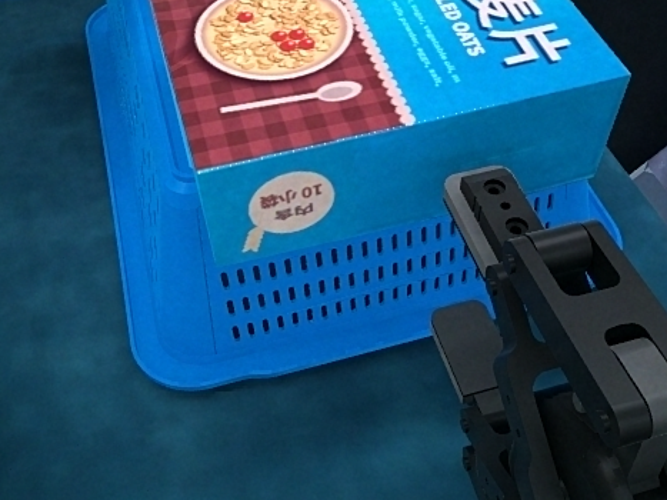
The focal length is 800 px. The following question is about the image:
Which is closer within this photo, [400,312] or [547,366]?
[547,366]

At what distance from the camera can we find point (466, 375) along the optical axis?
0.283 m

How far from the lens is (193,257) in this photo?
35.8 cm

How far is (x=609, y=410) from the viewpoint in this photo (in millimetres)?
163

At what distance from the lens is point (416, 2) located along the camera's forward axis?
322mm

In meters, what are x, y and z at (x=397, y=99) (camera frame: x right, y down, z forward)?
(0.023, -0.054, 0.286)

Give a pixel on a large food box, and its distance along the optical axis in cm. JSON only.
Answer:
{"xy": [390, 72], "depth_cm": 29.6}

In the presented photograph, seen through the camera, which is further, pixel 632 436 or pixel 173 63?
pixel 173 63

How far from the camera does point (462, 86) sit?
11.38 inches

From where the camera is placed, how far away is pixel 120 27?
1.534 feet

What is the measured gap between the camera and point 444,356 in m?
0.290

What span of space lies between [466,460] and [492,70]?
0.143 m

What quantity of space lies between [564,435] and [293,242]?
0.142 meters

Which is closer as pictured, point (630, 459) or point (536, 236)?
point (630, 459)

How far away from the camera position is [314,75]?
29.6 cm

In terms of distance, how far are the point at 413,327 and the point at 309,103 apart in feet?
0.527

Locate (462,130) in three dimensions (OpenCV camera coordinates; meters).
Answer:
(0.047, -0.043, 0.287)

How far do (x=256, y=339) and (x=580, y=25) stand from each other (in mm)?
209
